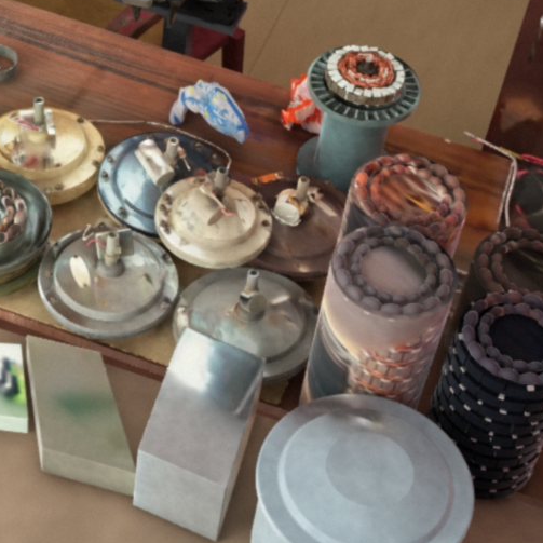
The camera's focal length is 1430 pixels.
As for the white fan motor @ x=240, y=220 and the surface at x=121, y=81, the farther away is the surface at x=121, y=81.
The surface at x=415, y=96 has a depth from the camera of 6.7 ft.
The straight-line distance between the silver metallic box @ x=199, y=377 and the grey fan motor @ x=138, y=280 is 0.7 ft.
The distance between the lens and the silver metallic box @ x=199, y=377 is 5.7 ft.
